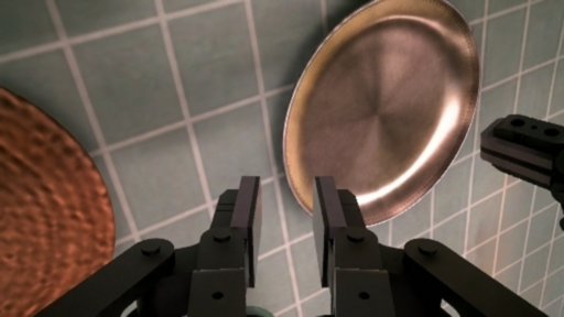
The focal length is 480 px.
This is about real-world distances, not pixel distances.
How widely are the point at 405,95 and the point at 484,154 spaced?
0.06 meters

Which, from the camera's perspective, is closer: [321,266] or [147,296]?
[147,296]

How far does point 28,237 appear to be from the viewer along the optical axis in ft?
0.66

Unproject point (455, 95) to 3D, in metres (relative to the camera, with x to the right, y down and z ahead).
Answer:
(0.107, -0.039, 0.297)

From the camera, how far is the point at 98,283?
11.5cm

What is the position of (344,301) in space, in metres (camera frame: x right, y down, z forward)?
(0.013, 0.030, 0.102)

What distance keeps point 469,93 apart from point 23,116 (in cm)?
24.2

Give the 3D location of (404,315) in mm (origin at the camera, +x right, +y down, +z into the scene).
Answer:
(33, 43, 130)

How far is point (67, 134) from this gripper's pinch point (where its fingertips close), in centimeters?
9.5

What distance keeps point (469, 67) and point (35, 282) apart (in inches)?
10.09

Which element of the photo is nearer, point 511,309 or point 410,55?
point 511,309

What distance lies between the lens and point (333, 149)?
270mm

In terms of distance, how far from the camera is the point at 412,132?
29.6cm

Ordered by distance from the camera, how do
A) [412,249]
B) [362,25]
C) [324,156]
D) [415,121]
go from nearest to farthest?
1. [412,249]
2. [362,25]
3. [324,156]
4. [415,121]

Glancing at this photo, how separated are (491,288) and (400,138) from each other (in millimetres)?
186

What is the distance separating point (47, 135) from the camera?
0.19m

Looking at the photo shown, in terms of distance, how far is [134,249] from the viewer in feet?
0.42

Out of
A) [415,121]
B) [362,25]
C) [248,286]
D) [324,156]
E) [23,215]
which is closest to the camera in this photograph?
[248,286]

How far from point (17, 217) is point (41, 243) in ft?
0.05

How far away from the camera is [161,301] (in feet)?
0.42

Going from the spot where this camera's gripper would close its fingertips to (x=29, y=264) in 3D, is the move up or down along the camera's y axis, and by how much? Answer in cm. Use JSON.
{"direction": "down", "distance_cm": 2.8}

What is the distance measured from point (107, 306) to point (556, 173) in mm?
205

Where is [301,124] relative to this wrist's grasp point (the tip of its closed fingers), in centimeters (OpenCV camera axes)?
(0.8, -3.5, 8.0)

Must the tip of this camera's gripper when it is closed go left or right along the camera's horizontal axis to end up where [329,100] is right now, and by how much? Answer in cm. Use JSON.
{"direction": "right", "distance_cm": 2.3}

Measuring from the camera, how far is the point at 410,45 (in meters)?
0.27

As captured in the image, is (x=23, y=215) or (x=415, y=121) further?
(x=415, y=121)

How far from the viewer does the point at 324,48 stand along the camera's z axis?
233 mm
